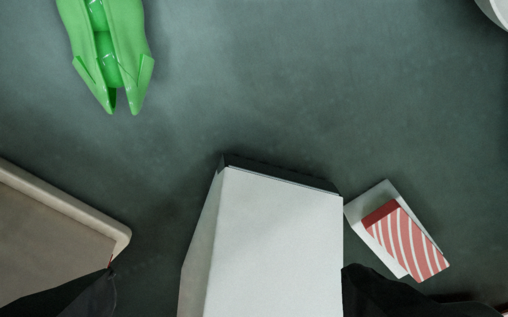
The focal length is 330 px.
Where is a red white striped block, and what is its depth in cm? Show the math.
Pixel: (426, 256)
Endpoints: (390, 255), (421, 229)
Size in the image = sqrt((421 - 390)**2 + (255 - 229)**2) = 40 px
True size ~ 2.5 cm
Distance from the camera = focal length * true size / size in the image = 330 * 2.5 / 40 = 20.6 cm
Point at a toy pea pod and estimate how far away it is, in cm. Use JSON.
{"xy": [124, 21], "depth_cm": 13.7}
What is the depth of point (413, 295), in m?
0.07
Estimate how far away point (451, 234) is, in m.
0.25
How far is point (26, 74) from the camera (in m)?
0.17
